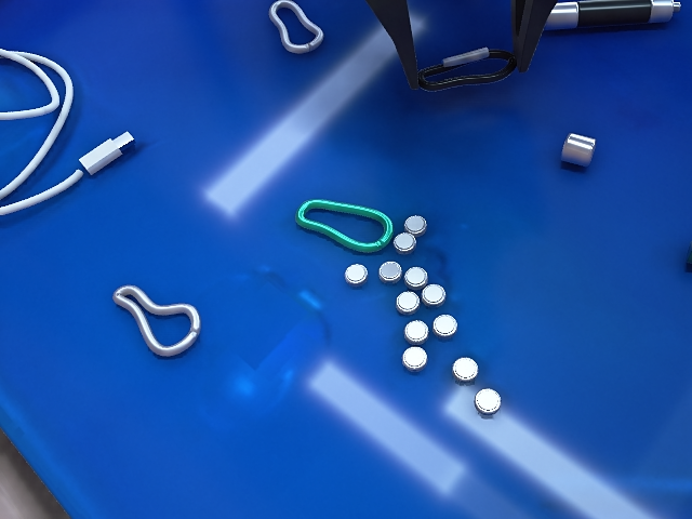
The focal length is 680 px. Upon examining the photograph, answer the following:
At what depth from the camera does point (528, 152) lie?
0.30 m

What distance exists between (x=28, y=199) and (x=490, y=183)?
0.21 m

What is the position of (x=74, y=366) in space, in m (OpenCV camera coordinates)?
(-0.112, 0.044, 0.280)

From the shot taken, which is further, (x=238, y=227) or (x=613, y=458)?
(x=238, y=227)

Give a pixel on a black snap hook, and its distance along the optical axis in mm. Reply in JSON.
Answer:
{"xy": [484, 54], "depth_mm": 307}

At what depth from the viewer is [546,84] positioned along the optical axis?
32.0 centimetres

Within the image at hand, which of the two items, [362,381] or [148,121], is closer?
[362,381]

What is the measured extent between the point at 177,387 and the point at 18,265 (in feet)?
0.34

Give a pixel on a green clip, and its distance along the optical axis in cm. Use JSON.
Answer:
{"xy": [307, 207], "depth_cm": 29.9}

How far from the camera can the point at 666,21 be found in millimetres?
324

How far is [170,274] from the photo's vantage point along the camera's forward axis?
296mm

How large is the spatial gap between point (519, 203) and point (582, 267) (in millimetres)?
39

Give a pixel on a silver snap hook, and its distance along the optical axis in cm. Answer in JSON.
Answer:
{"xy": [188, 308], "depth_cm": 28.0}

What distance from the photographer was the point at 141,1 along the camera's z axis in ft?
1.30

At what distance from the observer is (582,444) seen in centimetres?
23.5

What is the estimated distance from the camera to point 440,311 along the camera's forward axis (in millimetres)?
268

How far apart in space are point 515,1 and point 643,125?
7.9 centimetres

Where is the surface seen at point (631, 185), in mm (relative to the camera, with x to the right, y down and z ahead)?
(120, -31, 285)

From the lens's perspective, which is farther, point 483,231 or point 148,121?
point 148,121

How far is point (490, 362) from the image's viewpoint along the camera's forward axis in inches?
10.04
